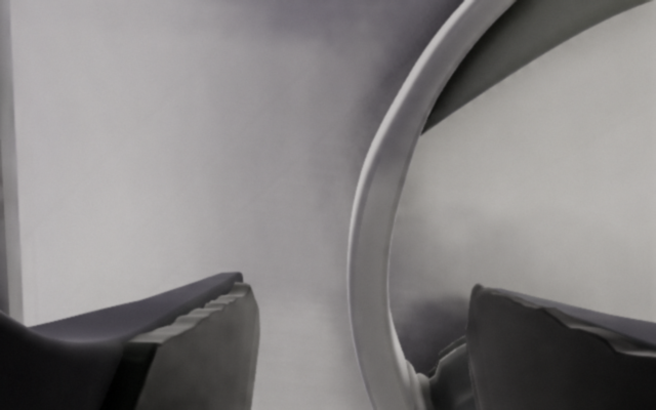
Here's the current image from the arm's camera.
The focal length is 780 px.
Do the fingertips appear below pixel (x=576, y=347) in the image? No.
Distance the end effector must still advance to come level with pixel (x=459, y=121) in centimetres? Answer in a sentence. Along the gripper's pointing direction, pixel (x=459, y=121) lies ahead of the fingertips by 8.0 centimeters.
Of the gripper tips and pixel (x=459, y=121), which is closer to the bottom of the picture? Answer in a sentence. The gripper tips are nearer the bottom of the picture than pixel (x=459, y=121).
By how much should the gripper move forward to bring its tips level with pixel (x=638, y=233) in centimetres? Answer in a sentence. Along the gripper's pointing direction, pixel (x=638, y=233) lies ahead of the fingertips by 6.9 centimeters.
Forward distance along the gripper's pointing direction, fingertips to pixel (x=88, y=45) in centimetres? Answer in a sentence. The along-axis distance from the fingertips to pixel (x=88, y=45) works out to 8.7 centimeters.
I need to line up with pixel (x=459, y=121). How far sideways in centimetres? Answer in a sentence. Measured left/right from the fingertips, pixel (x=459, y=121) sits 2.8 centimeters to the right.
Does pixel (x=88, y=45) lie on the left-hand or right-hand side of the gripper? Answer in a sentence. To bring the tool in line with pixel (x=88, y=45), nudge it left.
